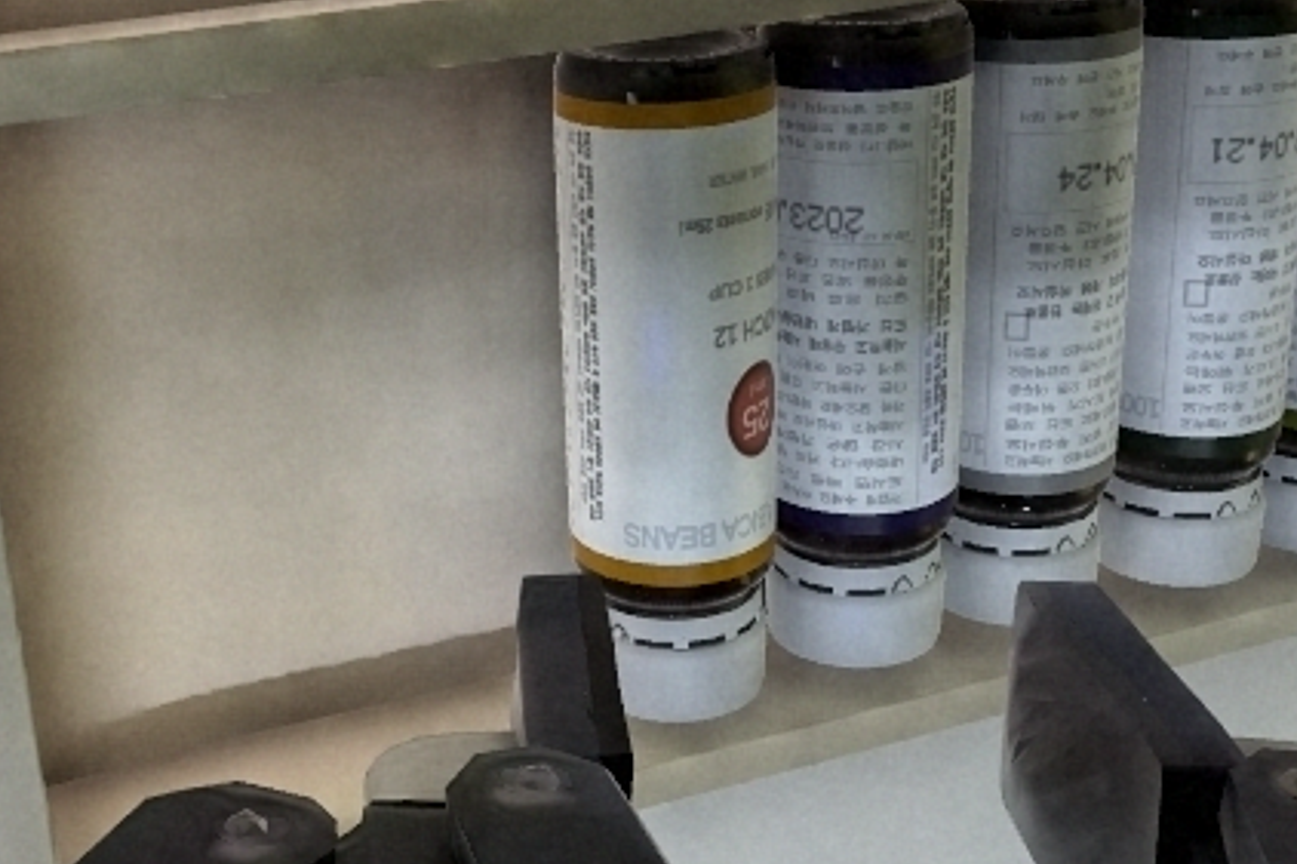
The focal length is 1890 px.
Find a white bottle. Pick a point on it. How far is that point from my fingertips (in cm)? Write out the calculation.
Where the fingertips would meet: at (788, 672), depth ≈ 17.0 cm
White bottle: at (665, 444), depth ≈ 20.7 cm
Forward = object depth - fingertip depth = 20.7 - 17.0 = 3.7 cm
Right of the fingertips ≈ -0.7 cm
Down from the fingertips ≈ -1.9 cm
Total distance = sqrt(forward^2 + right^2 + down^2) = sqrt(3.7^2 + (-0.7)^2 + (-1.9)^2) = 4.2 cm
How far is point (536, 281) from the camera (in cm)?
22.2
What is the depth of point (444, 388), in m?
0.22
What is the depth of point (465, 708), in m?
0.23
